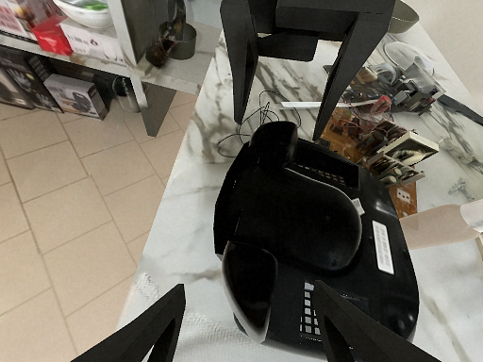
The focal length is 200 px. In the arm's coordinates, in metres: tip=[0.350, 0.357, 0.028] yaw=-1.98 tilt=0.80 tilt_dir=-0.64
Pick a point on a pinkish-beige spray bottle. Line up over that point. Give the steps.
Pinkish-beige spray bottle: at (430, 233)
Where the gripper would land: (240, 290)
Gap right in the image ≈ 0.169 m
Gap up in the image ≈ 0.046 m
Image right, in the arm's axes = (cos(yaw), sin(yaw)) = (cos(-1.98), sin(-1.98)) = (-0.398, -0.917)
Image up, in the arm's axes = (-sin(yaw), cos(yaw)) = (0.917, -0.398)
Move = gap right × image right + gap up × image up = 0.169 × (-0.398, -0.917) + 0.046 × (0.917, -0.398) = (-0.025, -0.173) m
Goal = tip + move = (0.350, 0.357) + (-0.025, -0.173) = (0.325, 0.184) m
Distance to move = √((-0.025)² + (-0.173)²) = 0.175 m
Lined up already (within 0.02 m)? 0.175 ≥ 0.02, so no
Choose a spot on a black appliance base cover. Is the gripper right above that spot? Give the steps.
Black appliance base cover: at (265, 232)
Where the gripper would land: (240, 290)
Gap right in the image ≈ 0.016 m
Gap up in the image ≈ 0.035 m
Image right, in the arm's axes = (cos(yaw), sin(yaw)) = (cos(-1.98), sin(-1.98)) = (-0.398, -0.917)
Image up, in the arm's axes = (-sin(yaw), cos(yaw)) = (0.917, -0.398)
Move = gap right × image right + gap up × image up = 0.016 × (-0.398, -0.917) + 0.035 × (0.917, -0.398) = (0.026, -0.029) m
Goal = tip + move = (0.350, 0.357) + (0.026, -0.029) = (0.376, 0.328) m
Distance to move = √(0.026² + (-0.029)²) = 0.039 m
Lined up (within 0.02 m)? 0.039 ≥ 0.02, so no
